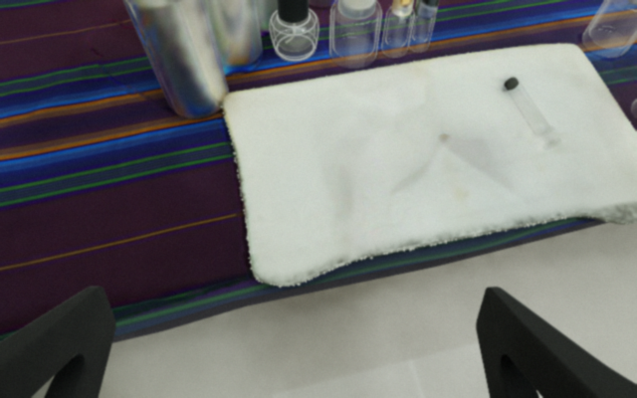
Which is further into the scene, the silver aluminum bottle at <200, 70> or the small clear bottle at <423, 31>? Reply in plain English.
Farther: the small clear bottle
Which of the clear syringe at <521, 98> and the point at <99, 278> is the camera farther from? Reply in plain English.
The clear syringe at <521, 98> is further away.
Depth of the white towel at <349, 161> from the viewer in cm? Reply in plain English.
Roughly 35.3 centimetres from the viewpoint.
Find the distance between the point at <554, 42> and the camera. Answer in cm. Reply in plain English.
43.4 centimetres or so.
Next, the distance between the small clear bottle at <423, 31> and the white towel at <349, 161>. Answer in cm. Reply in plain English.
Looks like 15.0 centimetres.
